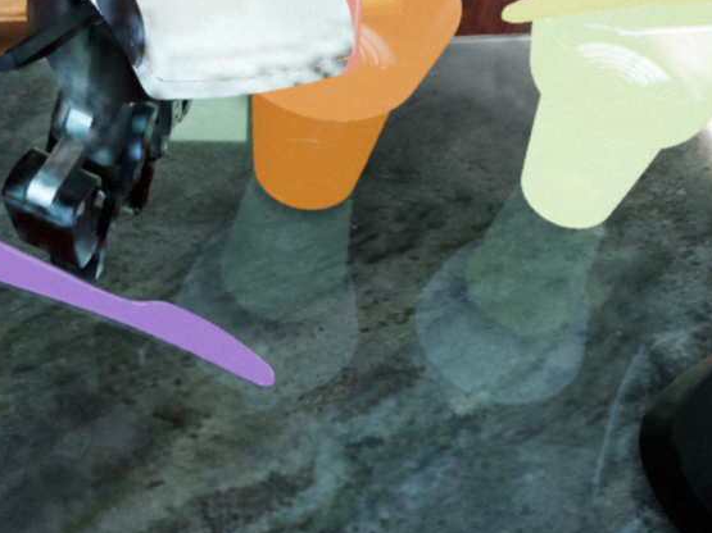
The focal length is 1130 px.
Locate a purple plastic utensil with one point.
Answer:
(214,350)

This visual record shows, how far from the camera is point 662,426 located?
1.800 ft

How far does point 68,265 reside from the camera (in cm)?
49.9

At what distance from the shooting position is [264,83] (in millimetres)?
333

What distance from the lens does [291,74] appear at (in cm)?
33.5

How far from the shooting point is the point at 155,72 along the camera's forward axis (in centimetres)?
31.6

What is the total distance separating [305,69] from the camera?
0.336 meters

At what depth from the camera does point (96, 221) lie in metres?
0.468

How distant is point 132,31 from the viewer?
0.321 meters
